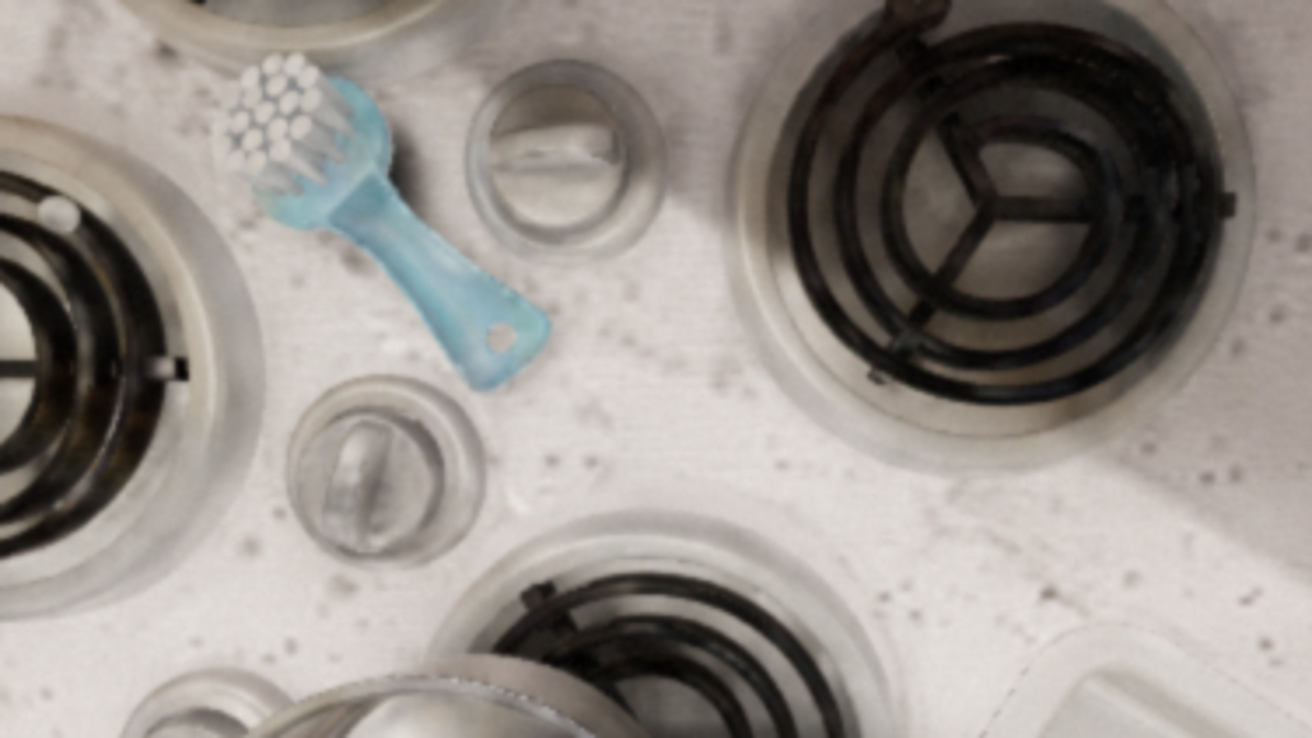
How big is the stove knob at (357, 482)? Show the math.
Real size ≈ 3.7 cm
Edge pixels: (297, 482), (443, 482)
Apparent size = 443 - 297 = 146 px
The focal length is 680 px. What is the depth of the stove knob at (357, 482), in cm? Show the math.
Distance from the camera = focal length * real size / apparent size = 680 * 3.7 / 146 = 17.2 cm
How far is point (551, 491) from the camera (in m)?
0.185
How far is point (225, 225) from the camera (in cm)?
18.3
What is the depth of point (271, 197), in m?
0.168
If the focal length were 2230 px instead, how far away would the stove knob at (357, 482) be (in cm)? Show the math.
Distance from the camera = focal length * real size / apparent size = 2230 * 3.7 / 146 = 56.5 cm
